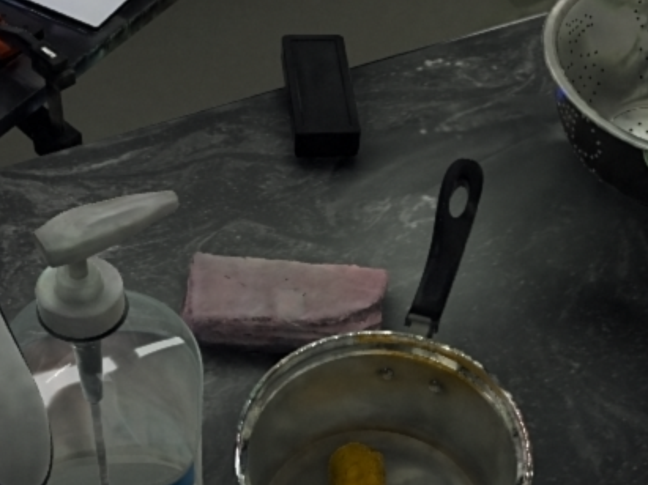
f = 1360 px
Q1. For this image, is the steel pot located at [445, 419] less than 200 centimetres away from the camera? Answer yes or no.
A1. yes

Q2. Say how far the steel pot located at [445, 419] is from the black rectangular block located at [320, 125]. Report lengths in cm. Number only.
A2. 30.9

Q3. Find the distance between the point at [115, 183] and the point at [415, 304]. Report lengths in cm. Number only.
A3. 31.4

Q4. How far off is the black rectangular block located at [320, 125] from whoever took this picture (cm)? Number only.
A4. 109.8

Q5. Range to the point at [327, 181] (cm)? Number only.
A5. 109.2

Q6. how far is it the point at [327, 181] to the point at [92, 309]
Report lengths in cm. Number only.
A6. 46.9

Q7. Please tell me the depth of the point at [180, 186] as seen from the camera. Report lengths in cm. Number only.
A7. 107.9

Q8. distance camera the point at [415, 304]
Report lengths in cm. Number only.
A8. 86.9

